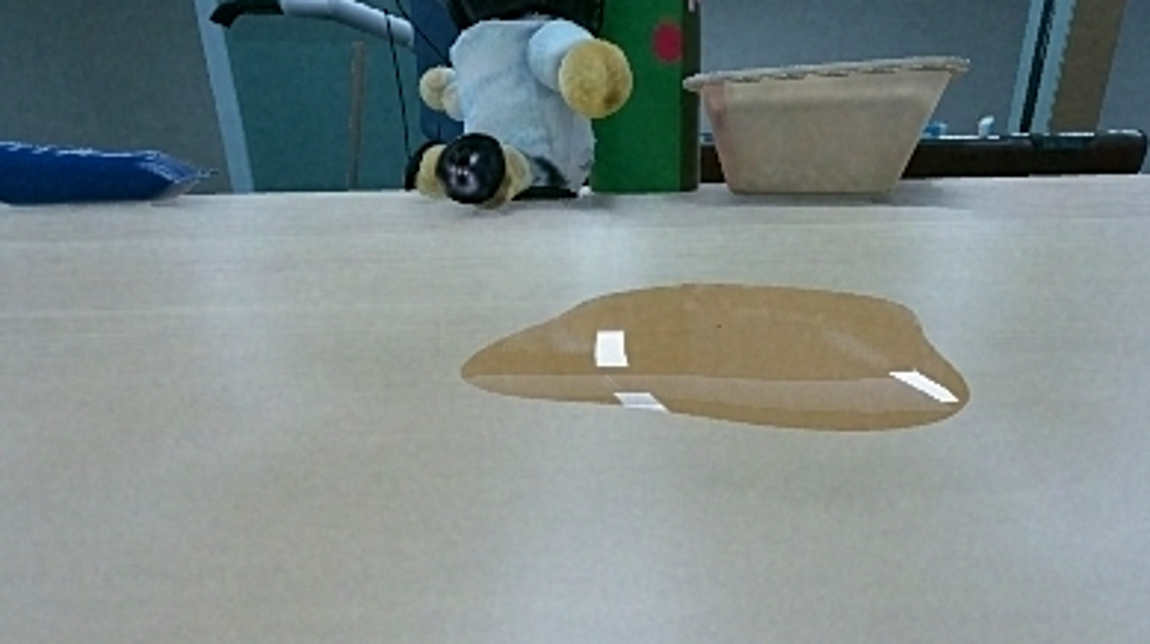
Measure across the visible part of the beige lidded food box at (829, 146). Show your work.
Real span: about 5.4 cm
Endpoints: (825, 74), (833, 194)
Apparent span = sqrt((833 - 825)^2 + (194 - 74)^2) = 120 px
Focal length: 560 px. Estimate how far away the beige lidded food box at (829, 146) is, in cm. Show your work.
Depth = focal length * real span / apparent span = 560 * 5.4 / 120 = 25.2 cm
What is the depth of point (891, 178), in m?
0.259
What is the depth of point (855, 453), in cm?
4.2
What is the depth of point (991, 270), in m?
0.105
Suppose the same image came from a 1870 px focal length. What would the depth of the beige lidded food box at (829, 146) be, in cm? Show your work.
Depth = focal length * real span / apparent span = 1870 * 5.4 / 120 = 84.2 cm
